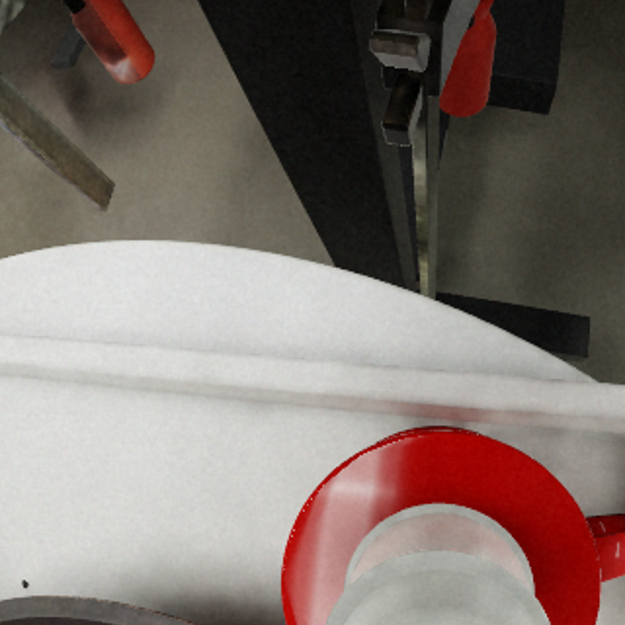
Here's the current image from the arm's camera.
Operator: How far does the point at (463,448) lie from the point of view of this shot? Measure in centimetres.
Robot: Approximately 13.6 cm.
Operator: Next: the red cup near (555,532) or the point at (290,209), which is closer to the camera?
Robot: The red cup near (555,532) is closer to the camera.
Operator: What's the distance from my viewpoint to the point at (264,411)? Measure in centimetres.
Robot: Looks like 22.9 cm.
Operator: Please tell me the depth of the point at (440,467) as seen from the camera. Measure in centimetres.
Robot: It's about 13.6 cm away.
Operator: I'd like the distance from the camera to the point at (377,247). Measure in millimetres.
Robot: Its depth is about 587 mm.
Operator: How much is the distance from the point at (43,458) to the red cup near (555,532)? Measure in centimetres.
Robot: They're about 21.8 cm apart.
